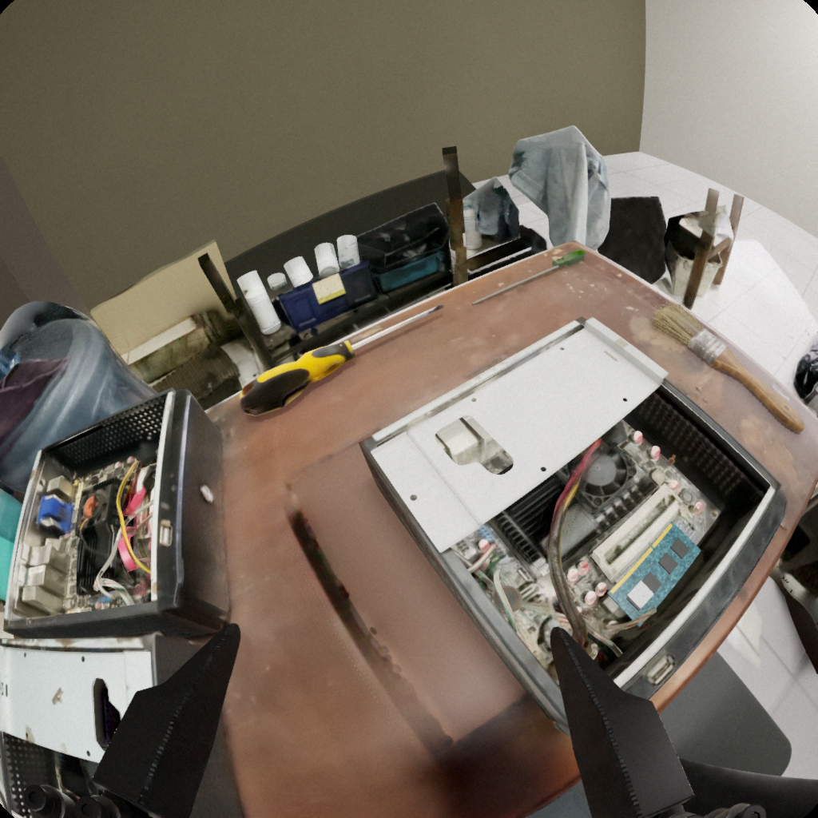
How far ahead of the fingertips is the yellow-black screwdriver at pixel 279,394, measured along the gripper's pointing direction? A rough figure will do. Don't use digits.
Nine inches
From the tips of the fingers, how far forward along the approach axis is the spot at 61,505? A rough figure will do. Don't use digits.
Six inches
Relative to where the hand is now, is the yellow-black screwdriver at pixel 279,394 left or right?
Left
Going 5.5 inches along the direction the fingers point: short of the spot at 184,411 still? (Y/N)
Y
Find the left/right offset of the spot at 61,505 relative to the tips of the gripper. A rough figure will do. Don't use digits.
Left: thirteen inches
